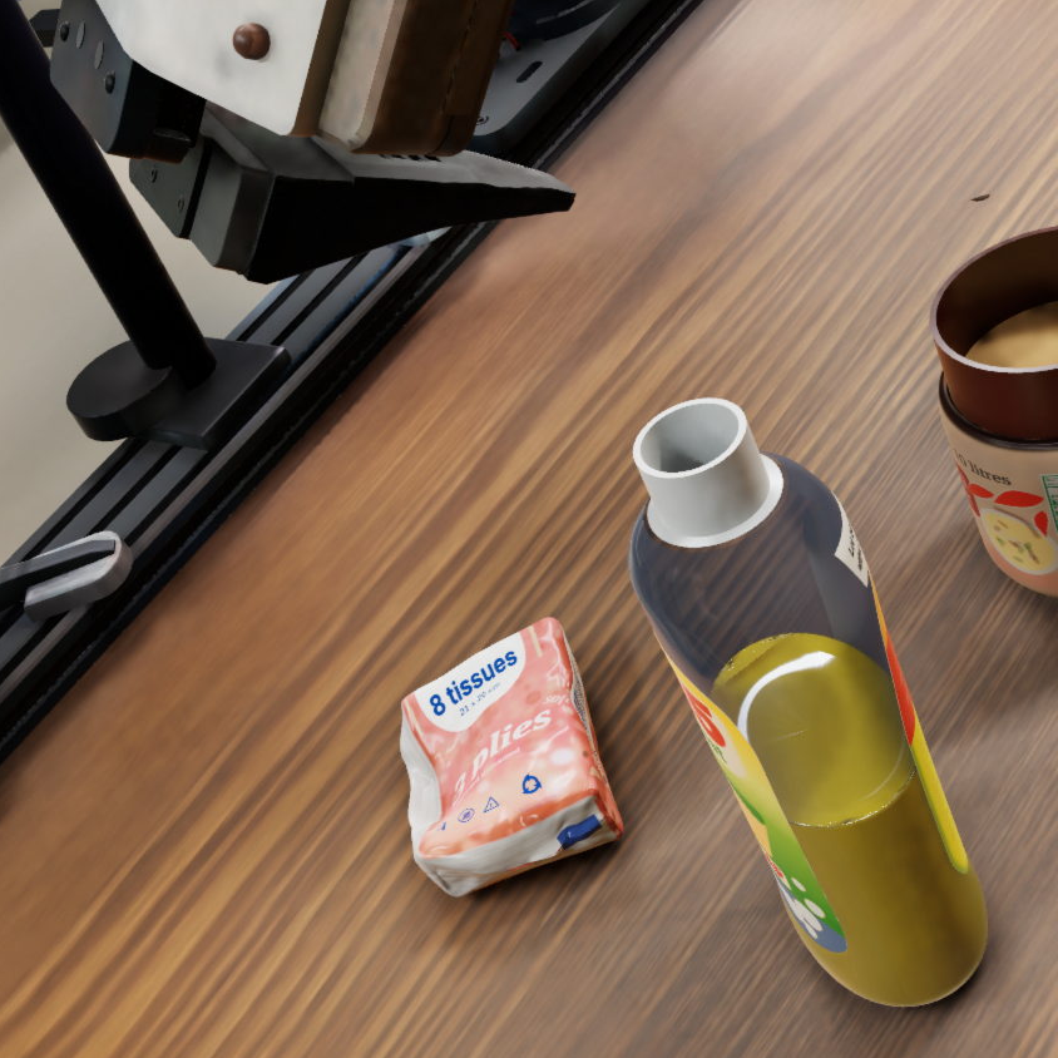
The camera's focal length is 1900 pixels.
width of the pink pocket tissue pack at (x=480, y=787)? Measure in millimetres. 56 mm
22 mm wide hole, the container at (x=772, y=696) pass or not No
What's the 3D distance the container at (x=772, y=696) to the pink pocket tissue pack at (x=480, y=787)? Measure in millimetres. 157 mm
